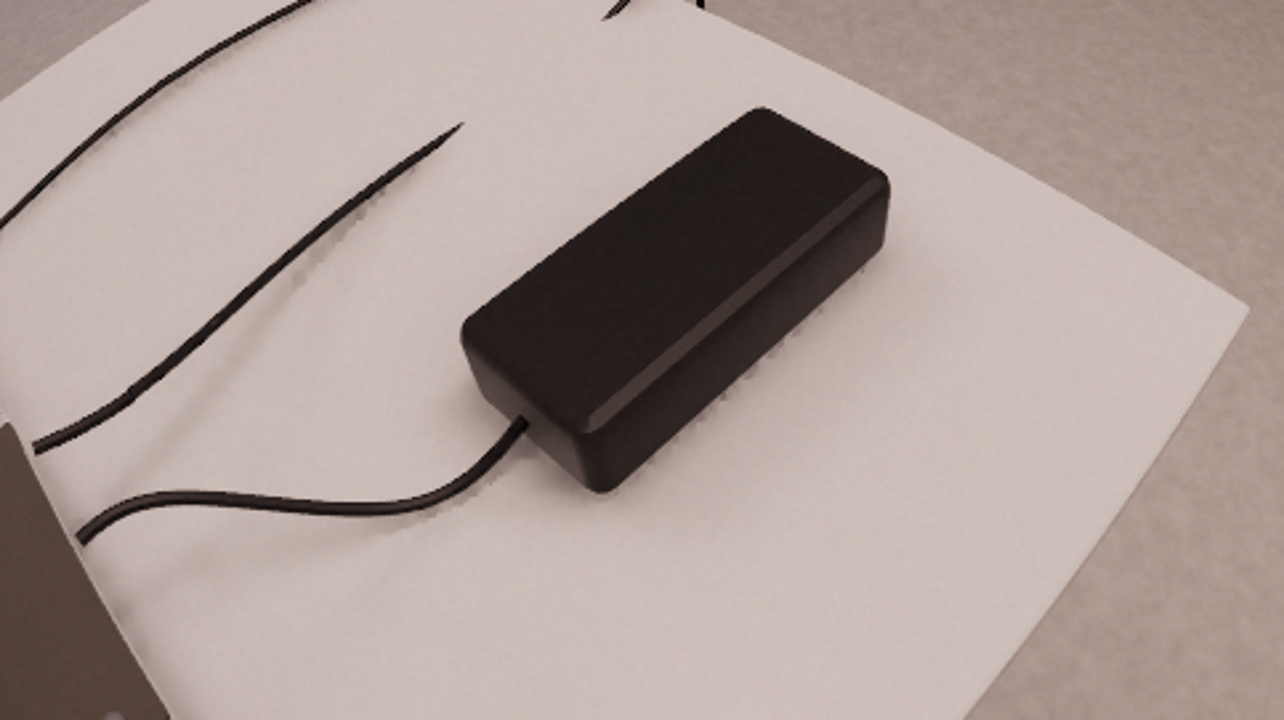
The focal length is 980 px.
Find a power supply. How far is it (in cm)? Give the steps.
Position in the image: (793, 235)
Edge pixels: (613, 207), (754, 363)
Size in the image = √((754 - 613)² + (363 - 207)²) = 210 px
Actual size ≈ 6.2 cm
Distance from the camera = focal length · actual size / size in the image = 980 · 6.2 / 210 = 28.9 cm
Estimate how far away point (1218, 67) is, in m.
1.417
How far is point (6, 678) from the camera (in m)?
0.214
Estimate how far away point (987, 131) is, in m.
1.323
